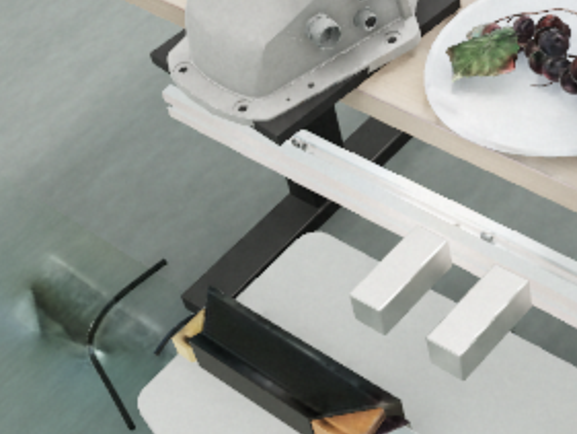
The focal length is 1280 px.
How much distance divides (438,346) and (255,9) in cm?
29.7

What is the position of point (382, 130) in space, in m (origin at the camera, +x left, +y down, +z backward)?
(-0.147, -0.135, -2.032)

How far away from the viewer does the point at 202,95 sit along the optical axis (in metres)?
1.041

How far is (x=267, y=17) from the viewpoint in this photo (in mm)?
989

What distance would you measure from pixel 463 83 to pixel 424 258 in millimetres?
150

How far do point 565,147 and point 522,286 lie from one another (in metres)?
0.106

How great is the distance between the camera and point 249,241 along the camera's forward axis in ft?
6.321

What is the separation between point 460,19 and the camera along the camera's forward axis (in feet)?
3.415

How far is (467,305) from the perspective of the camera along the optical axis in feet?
2.986

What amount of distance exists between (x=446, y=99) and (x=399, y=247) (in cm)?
12.2

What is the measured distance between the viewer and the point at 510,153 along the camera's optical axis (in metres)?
0.952

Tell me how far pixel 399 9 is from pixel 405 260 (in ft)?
0.725

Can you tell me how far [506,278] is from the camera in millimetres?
919

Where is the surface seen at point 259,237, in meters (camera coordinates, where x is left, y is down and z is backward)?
(0.043, 0.031, -1.928)

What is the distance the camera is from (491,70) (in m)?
0.977

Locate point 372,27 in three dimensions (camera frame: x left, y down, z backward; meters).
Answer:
(-0.066, -0.150, -1.026)

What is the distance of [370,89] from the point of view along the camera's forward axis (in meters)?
1.029
